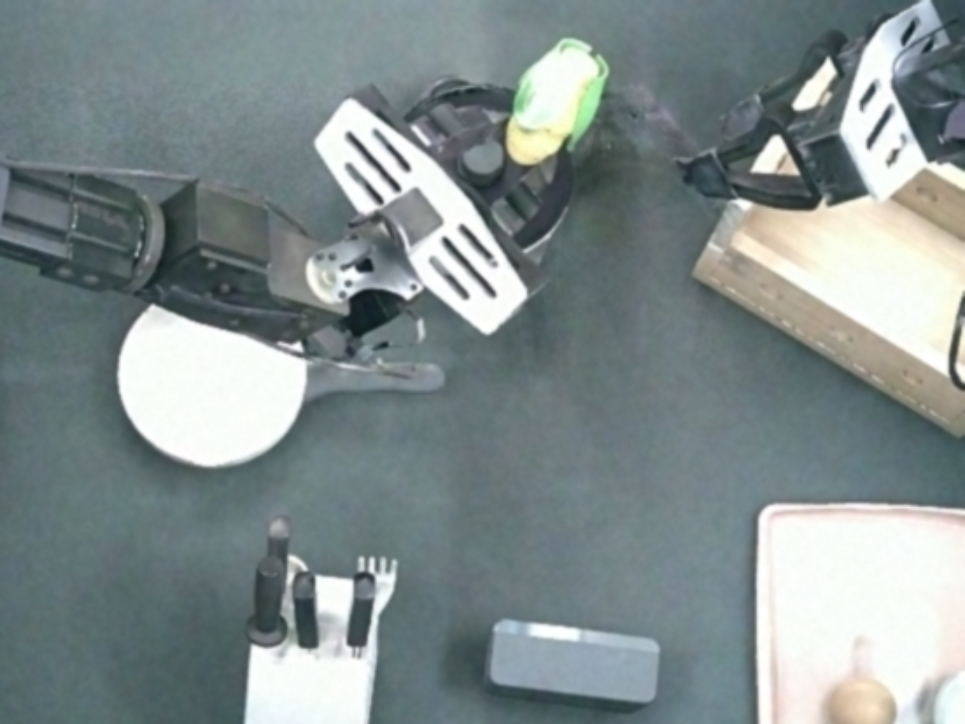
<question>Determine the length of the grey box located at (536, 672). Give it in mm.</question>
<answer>102 millimeters</answer>
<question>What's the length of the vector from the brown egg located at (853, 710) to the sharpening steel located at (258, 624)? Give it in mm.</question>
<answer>371 millimeters</answer>
